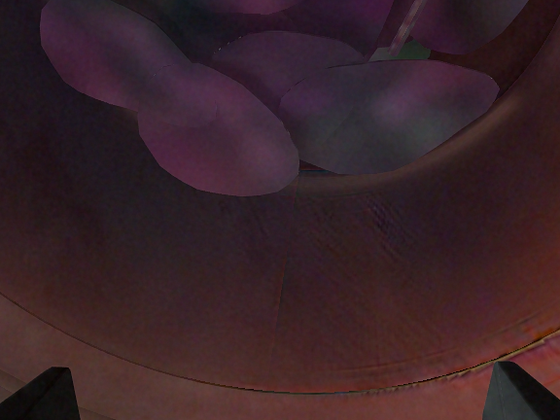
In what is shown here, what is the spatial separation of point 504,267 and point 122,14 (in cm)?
13.6

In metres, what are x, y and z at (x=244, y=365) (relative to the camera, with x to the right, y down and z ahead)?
(-0.011, 0.048, 0.210)

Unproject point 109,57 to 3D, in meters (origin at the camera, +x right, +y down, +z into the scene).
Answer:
(-0.052, -0.046, 0.208)

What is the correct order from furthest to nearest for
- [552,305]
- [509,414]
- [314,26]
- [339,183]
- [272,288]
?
[339,183], [272,288], [314,26], [552,305], [509,414]

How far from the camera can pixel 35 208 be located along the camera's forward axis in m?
0.212

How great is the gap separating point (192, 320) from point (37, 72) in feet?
0.321

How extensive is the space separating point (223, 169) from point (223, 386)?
0.069 m

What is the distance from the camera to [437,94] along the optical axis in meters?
0.207

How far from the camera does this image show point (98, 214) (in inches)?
9.02

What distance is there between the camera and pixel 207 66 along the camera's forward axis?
202 mm

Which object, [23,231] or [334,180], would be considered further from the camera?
[334,180]

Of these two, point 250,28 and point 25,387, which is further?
point 250,28

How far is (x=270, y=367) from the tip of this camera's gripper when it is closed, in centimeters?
10.0

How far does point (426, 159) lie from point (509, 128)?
4.0 cm

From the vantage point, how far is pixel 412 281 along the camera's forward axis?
0.732ft

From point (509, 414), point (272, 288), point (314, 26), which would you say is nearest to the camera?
point (509, 414)

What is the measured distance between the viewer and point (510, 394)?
97 millimetres

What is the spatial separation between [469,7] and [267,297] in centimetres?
11.7

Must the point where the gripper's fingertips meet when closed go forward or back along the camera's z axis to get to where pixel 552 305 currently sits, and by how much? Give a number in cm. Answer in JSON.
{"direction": "forward", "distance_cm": 7.2}

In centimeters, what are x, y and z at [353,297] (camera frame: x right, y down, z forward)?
(2.5, 2.9, 22.7)

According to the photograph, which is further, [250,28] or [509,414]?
[250,28]

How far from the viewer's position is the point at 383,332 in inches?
8.36

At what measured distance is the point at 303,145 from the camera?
0.711 feet

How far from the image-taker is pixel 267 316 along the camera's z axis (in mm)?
225

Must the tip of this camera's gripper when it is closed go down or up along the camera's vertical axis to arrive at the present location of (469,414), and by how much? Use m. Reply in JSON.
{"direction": "down", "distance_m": 0.028}

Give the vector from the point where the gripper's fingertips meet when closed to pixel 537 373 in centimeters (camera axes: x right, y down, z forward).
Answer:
(6.9, 1.5, 6.9)

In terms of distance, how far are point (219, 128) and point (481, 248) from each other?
93 millimetres
